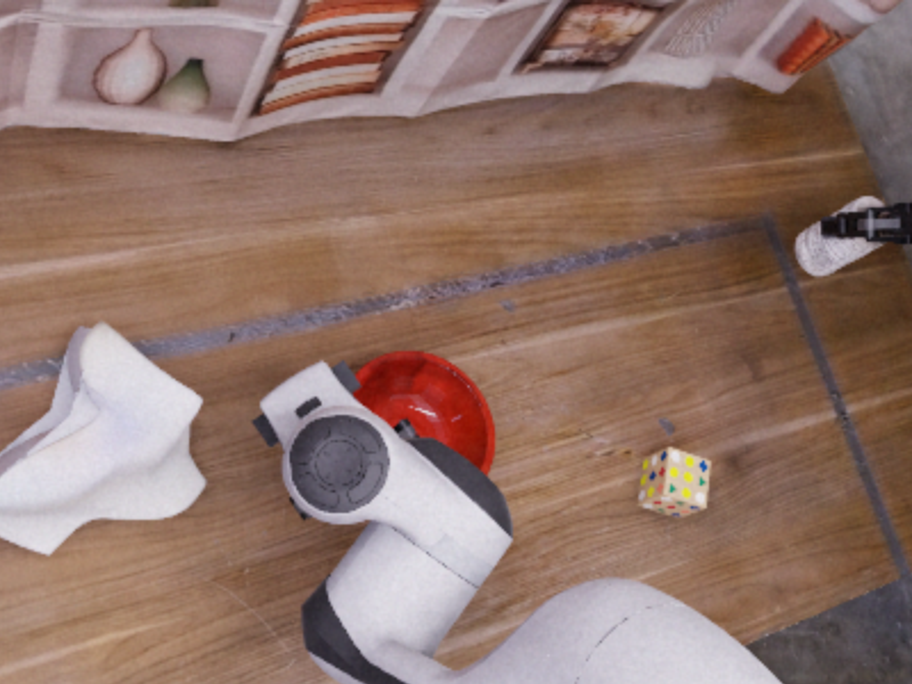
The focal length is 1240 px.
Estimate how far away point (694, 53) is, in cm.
154.2
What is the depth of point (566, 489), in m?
1.353
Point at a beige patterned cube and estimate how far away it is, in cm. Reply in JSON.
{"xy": [678, 486], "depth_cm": 135.8}
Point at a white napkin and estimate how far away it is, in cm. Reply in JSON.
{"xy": [124, 448], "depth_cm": 105.1}
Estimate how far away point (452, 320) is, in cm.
134.7
